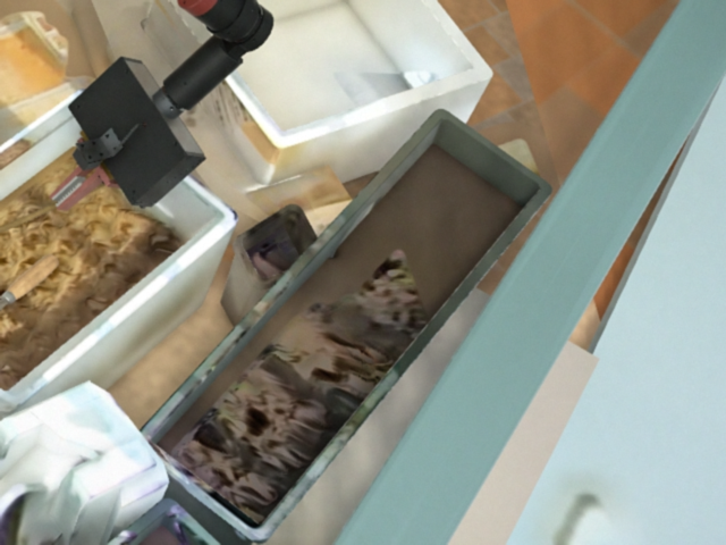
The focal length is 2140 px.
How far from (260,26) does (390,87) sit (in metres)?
0.617

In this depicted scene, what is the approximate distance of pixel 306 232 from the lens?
2.538 meters

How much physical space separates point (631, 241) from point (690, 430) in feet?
1.153

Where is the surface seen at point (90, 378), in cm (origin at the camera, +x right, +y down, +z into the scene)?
(-30.1, 11.7, 236.4)

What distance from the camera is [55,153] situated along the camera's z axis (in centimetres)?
249.8

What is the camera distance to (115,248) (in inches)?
97.23

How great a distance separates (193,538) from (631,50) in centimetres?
124.6

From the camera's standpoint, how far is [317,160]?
104.75 inches

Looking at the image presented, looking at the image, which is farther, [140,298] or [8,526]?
[140,298]

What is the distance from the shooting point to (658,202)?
9.548 feet

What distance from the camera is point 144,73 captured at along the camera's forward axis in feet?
7.747

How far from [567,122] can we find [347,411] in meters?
0.782

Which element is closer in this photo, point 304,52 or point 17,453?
point 17,453

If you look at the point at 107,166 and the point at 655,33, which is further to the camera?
the point at 655,33

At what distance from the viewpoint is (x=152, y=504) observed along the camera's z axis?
2170 mm

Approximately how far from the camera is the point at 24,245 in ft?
7.946

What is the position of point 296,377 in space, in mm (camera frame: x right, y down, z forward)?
(-72, 114, 2336)
